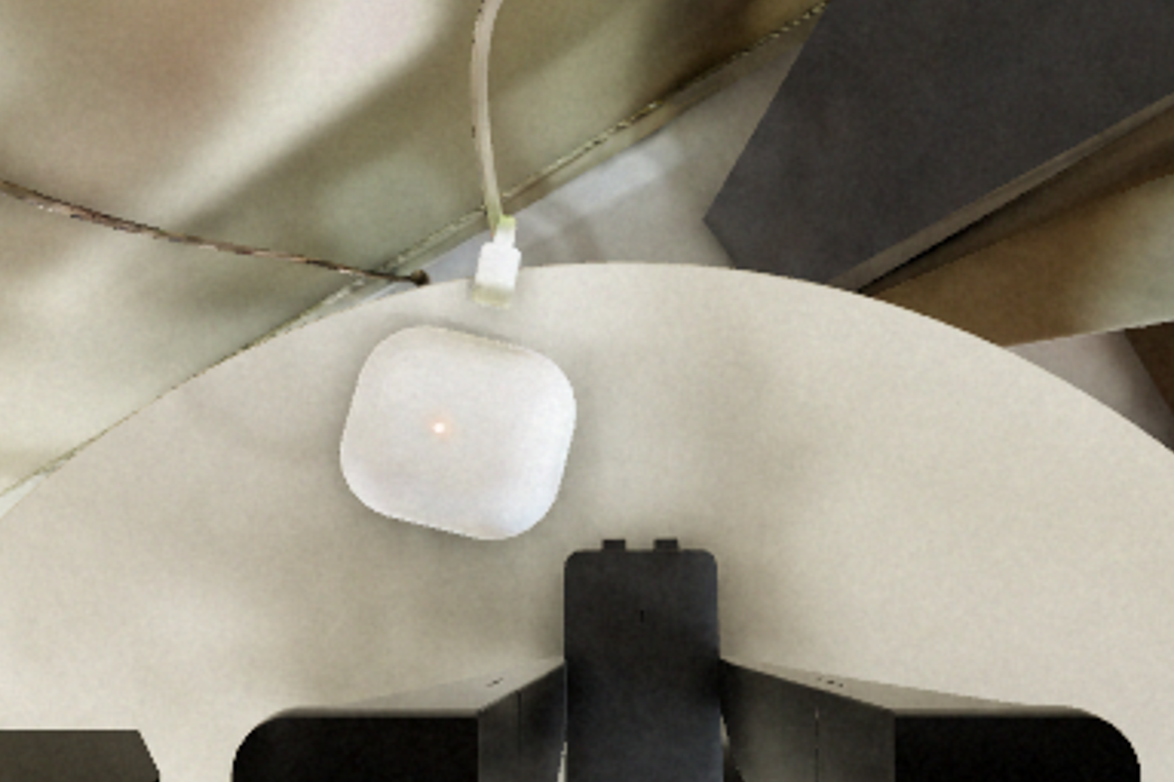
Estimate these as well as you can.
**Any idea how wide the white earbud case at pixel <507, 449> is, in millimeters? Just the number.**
51

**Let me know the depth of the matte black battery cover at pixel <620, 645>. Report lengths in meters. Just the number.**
0.140

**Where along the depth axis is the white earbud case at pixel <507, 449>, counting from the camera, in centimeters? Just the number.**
14.4

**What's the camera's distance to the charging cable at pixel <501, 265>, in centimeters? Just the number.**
16.4

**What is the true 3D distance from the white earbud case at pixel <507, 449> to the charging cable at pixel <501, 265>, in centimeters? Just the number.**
4.9

